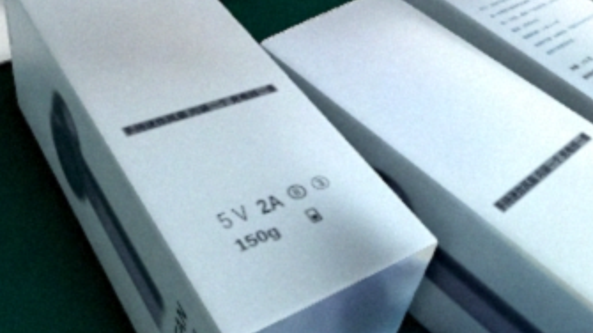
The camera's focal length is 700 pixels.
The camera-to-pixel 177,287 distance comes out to 18.7 cm.
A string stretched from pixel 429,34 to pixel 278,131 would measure 8.7 cm.
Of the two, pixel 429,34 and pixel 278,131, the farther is pixel 429,34.
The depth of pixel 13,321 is 24.1 cm.
